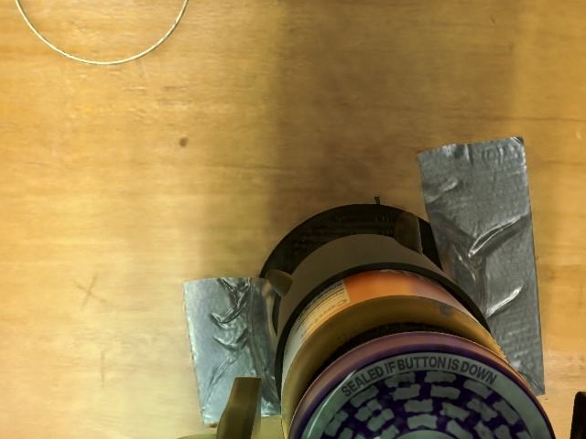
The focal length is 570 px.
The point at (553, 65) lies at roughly 25.4 centimetres from the camera.
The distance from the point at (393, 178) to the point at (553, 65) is 8.8 centimetres.
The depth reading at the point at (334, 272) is 20.3 centimetres.
